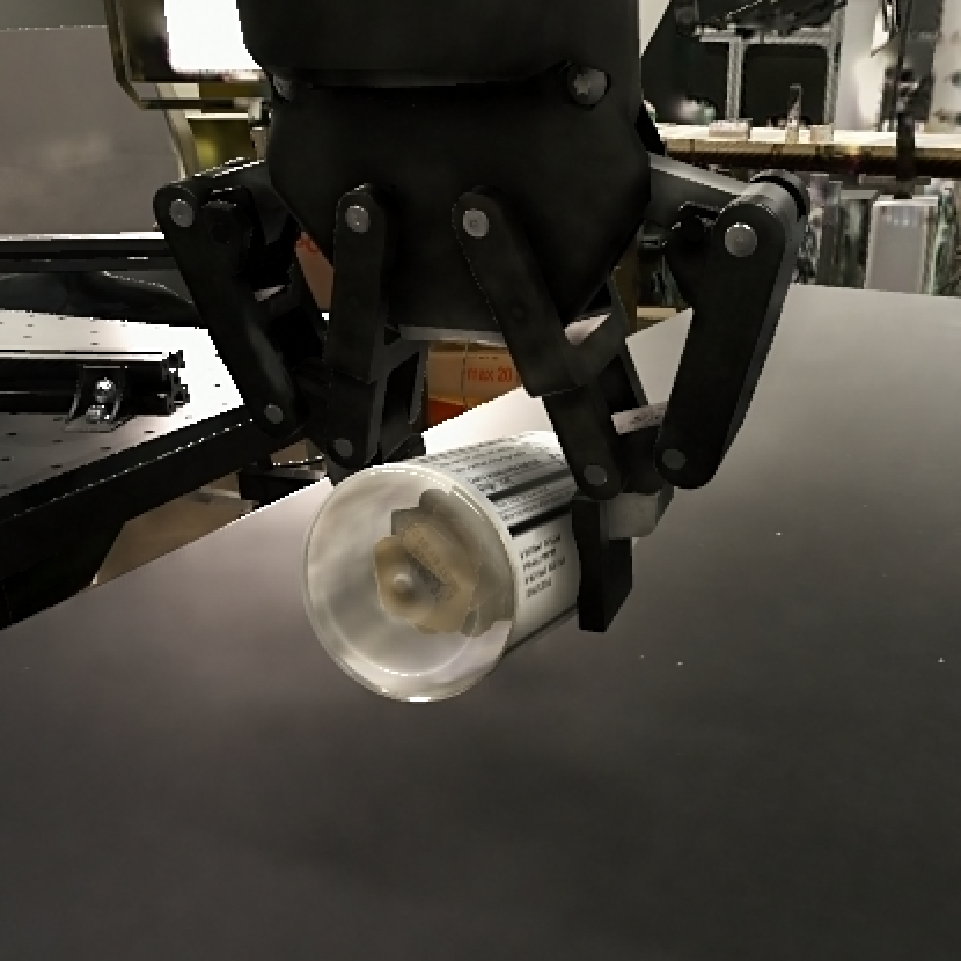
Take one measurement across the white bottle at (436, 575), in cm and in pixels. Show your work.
Physical size ≈ 6.0 cm
Endpoints: (303, 606), (576, 544)
Apparent size = √((576 - 303)² + (606 - 544)²) = 280 px
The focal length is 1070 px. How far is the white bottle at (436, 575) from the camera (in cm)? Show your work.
Depth = focal length · physical size / apparent size = 1070 · 6.0 / 280 = 22.9 cm
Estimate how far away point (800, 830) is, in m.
0.269
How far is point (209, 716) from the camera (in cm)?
31.4
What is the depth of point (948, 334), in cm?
80.2
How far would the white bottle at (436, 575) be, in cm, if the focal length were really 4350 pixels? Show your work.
Depth = focal length · physical size / apparent size = 4350 · 6.0 / 280 = 93.2 cm
